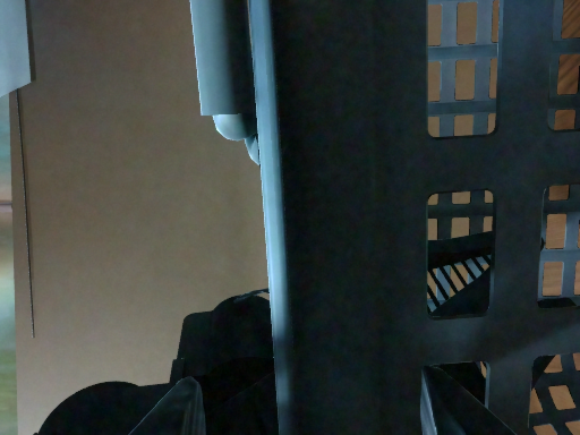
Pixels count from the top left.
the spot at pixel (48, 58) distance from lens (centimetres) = 61.5
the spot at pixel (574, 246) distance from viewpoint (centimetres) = 35.8
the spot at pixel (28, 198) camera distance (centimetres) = 61.3
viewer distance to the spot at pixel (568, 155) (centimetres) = 9.3
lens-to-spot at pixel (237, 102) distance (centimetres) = 7.3
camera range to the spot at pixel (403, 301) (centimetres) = 9.8
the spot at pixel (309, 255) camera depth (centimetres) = 9.4
